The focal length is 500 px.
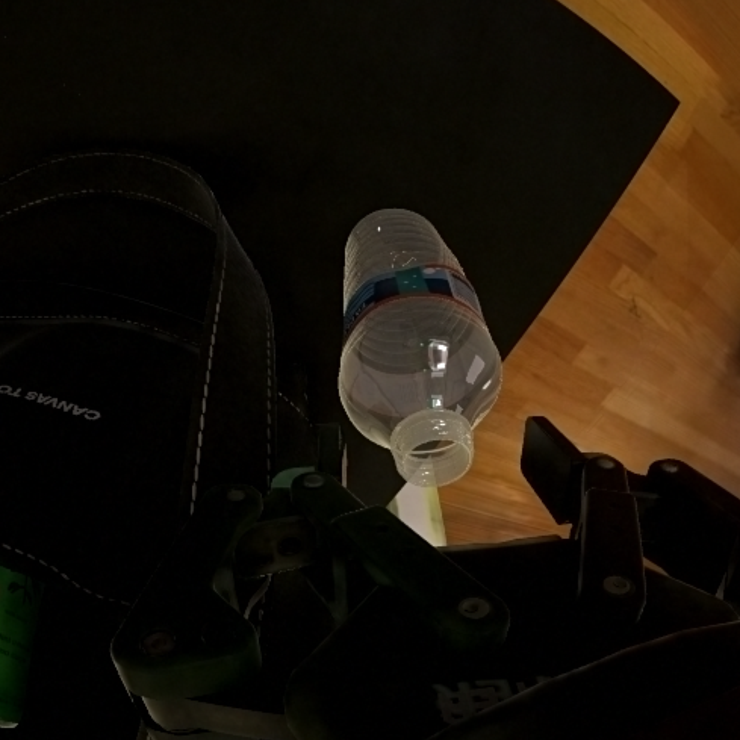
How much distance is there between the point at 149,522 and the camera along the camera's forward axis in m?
0.20

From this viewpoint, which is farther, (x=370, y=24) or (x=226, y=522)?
(x=370, y=24)

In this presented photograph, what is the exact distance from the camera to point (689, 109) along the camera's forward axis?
2.104 ft

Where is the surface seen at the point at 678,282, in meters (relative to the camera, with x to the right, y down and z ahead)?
(0.611, -0.172, 0.841)

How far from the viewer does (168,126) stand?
0.26 metres

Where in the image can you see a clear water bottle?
(412, 353)

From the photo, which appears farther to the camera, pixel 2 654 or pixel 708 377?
pixel 708 377

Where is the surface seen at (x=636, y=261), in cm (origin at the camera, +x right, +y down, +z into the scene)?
(49.3, -20.0, 81.4)

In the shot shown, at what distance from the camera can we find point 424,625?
0.07 meters

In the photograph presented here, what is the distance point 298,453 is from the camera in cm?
34.1

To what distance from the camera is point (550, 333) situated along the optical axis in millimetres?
901

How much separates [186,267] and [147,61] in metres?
0.14

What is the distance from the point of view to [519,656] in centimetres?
6.6

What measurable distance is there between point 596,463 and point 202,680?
0.353ft

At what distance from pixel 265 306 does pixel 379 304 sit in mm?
45

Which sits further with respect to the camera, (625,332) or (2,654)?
(625,332)

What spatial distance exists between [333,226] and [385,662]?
280mm

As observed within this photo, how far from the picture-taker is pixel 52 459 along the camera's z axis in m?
0.19
